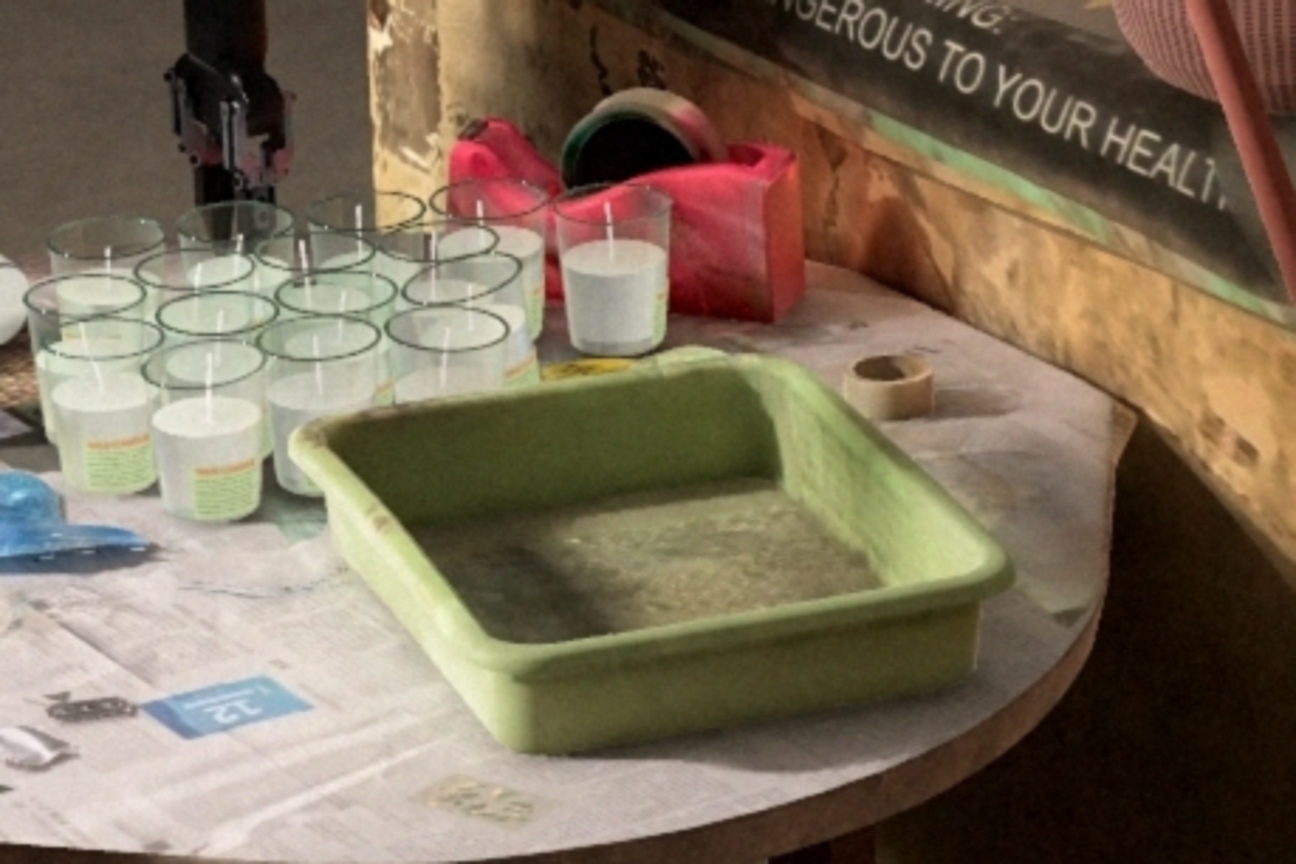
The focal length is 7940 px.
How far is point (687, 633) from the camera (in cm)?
401.3
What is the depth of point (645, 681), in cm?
403.2
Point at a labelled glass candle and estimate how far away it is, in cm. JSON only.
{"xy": [616, 283], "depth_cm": 453.9}
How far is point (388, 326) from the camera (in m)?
4.381
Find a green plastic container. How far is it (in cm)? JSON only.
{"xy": [537, 543], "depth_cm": 429.6}
